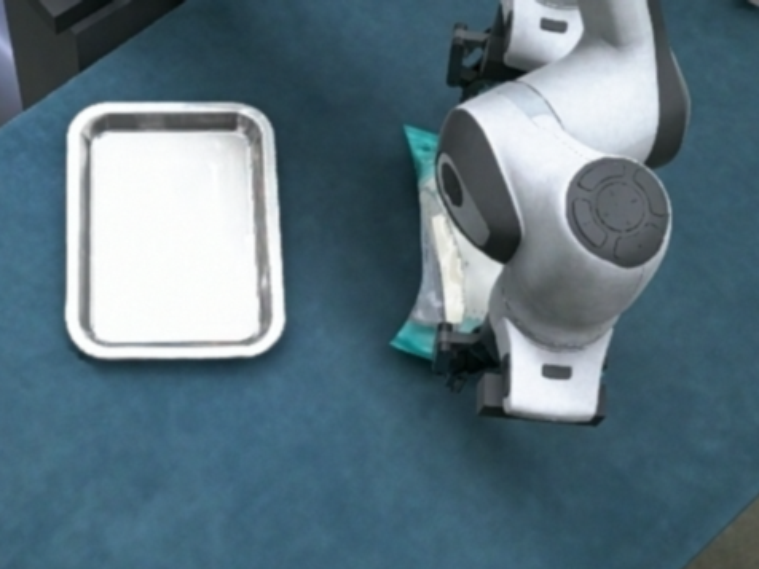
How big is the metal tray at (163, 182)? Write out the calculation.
Physical size ≈ 18.9 cm
Edge pixels: (66, 230), (279, 230)
Size in the image = 279 - 66 = 213 px
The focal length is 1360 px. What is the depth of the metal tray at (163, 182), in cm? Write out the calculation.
Distance = focal length · physical size / size in the image = 1360 · 18.9 / 213 = 120.7 cm
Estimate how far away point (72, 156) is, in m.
1.24
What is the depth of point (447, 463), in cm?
117.2
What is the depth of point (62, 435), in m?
1.16
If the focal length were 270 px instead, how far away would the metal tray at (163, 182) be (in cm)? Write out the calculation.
Distance = focal length · physical size / size in the image = 270 · 18.9 / 213 = 24.0 cm
